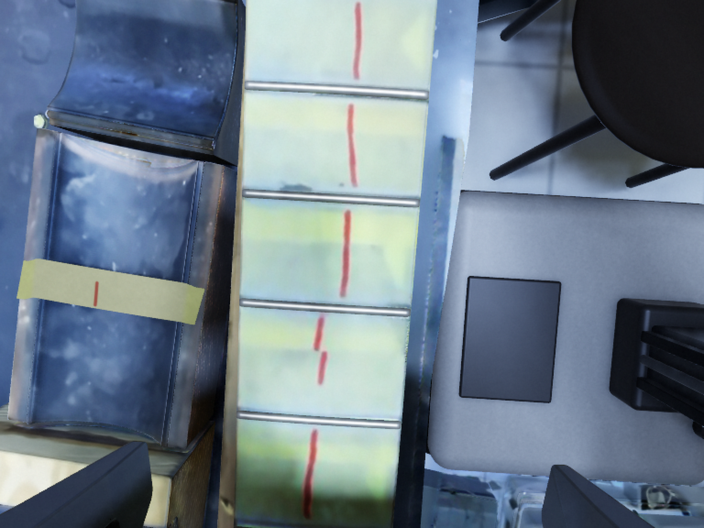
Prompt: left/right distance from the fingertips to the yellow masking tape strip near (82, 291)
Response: Compared with the fingertips, the yellow masking tape strip near (82, 291) sits off to the side by 10.2 cm left.

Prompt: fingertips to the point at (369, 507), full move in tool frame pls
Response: Using the gripper's own axes, the move from the fingertips to the point at (369, 507) is 0.5 cm right, 3.5 cm down and 2.6 cm forward.

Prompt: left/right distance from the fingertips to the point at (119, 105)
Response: Compared with the fingertips, the point at (119, 105) sits off to the side by 8.7 cm left.

